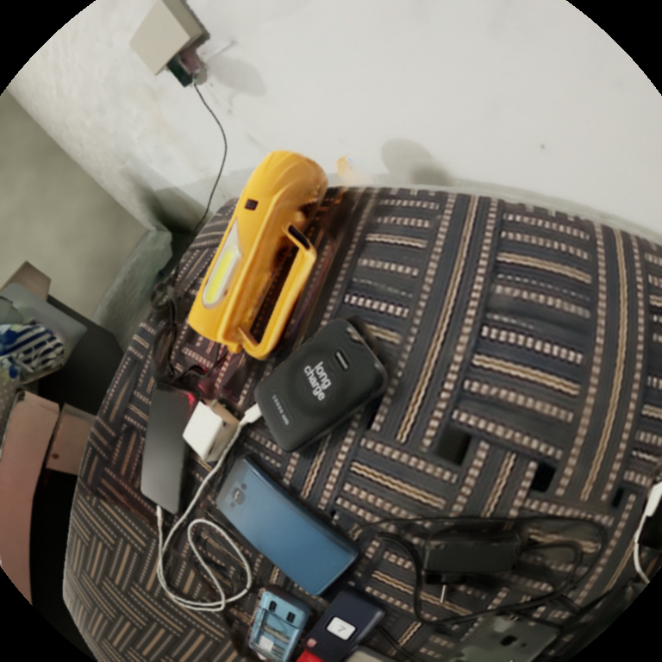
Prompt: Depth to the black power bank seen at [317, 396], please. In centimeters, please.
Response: 21.9

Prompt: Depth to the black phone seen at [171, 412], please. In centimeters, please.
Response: 28.6

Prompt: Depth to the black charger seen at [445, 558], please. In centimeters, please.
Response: 13.2

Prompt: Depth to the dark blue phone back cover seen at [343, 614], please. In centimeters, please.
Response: 15.4

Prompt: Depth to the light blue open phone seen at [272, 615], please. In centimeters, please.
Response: 17.3

